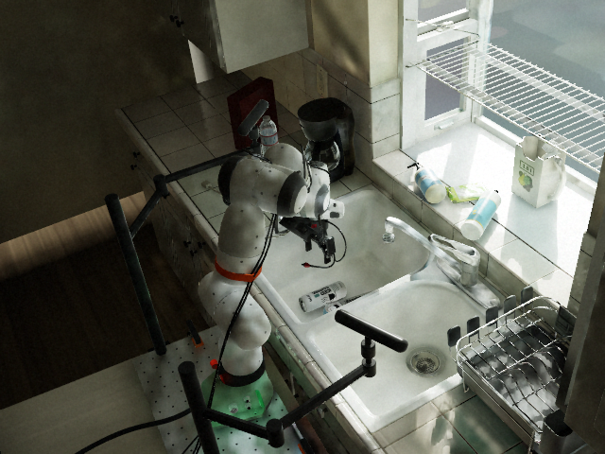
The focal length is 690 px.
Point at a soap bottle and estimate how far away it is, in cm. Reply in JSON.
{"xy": [428, 179], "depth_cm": 212.3}
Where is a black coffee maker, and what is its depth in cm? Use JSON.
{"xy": [321, 126], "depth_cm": 226.9}
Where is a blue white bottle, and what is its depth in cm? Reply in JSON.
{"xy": [486, 211], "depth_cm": 198.9}
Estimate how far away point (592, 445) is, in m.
1.117
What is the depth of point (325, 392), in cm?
144.9
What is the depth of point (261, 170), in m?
1.585
